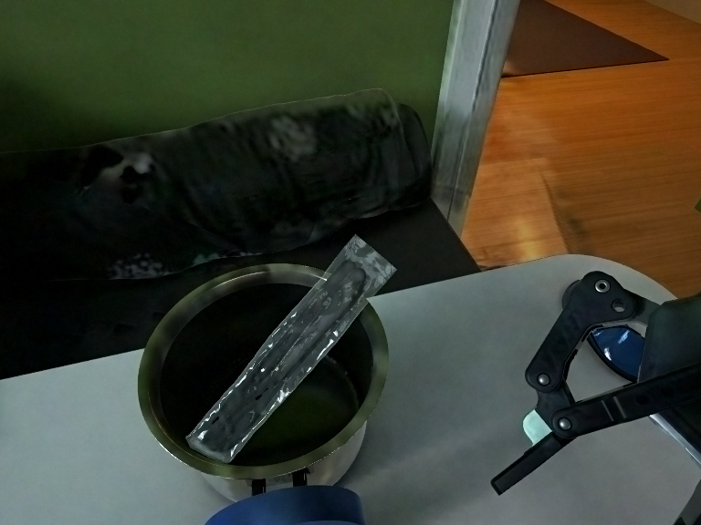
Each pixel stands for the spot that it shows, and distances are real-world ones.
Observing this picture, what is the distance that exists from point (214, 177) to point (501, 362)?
556 millimetres

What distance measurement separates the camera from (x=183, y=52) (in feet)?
2.516

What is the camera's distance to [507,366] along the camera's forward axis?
0.410 meters

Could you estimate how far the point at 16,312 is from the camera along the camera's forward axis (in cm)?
70.9

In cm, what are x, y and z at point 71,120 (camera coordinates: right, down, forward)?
(-52.6, -26.8, 79.4)

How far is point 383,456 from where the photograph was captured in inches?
13.67

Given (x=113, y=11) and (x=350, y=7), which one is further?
(x=350, y=7)

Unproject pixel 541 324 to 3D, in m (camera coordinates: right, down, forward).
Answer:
(0.203, 0.065, 0.448)

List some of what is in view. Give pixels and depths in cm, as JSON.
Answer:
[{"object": "crinkly wrapper", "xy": [241, 415], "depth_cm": 32.0}, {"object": "bolster cushion", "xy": [142, 204], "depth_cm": 71.1}]

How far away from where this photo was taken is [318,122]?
774 mm

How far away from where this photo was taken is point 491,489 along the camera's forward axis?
0.331 m

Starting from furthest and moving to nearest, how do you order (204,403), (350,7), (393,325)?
(350,7), (393,325), (204,403)

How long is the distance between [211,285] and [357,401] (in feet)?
0.534

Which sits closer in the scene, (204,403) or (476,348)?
(204,403)

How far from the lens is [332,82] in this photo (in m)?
0.873

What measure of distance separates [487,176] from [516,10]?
119.0 cm

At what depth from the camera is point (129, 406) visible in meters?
0.373

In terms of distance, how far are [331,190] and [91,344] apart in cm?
47.1
